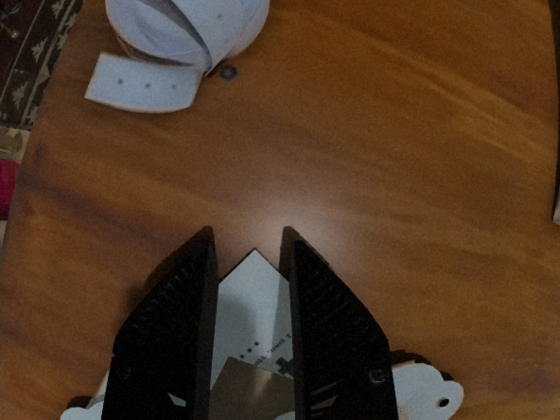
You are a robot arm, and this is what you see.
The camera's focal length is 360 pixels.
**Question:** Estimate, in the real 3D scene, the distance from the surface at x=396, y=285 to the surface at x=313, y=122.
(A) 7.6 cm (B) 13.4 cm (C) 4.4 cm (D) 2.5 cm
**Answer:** A

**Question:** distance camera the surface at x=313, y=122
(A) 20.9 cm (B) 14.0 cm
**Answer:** B

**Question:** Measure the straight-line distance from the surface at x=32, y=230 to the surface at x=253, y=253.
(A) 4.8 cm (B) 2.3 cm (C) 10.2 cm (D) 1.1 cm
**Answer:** C

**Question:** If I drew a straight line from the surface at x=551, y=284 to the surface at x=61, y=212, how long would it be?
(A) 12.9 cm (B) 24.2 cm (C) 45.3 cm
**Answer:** B

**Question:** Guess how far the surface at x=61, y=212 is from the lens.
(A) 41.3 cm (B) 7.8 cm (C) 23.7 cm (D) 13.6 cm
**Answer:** D

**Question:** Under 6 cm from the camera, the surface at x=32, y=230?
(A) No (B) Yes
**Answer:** A

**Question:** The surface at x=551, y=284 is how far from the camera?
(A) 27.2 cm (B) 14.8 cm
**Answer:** B

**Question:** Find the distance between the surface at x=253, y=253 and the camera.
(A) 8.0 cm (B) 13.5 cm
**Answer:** B

